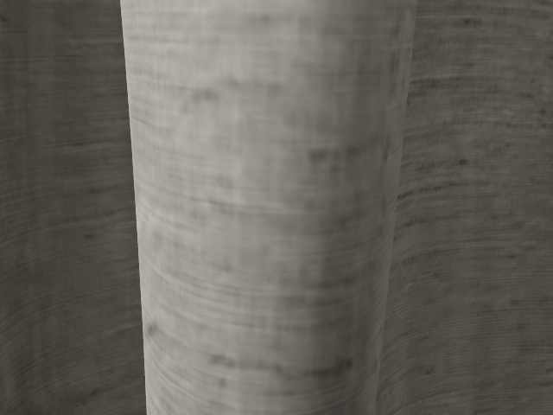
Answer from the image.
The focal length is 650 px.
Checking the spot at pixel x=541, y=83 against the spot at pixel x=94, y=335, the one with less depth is the spot at pixel x=94, y=335.
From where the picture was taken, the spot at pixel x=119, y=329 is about 7.2 in away.
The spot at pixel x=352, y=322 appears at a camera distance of 3.3 in.
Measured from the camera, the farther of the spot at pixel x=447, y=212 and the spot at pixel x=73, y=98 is the spot at pixel x=447, y=212.
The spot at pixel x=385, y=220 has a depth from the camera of 3.3 in.
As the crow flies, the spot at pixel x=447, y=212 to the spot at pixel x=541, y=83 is 2.0 in.
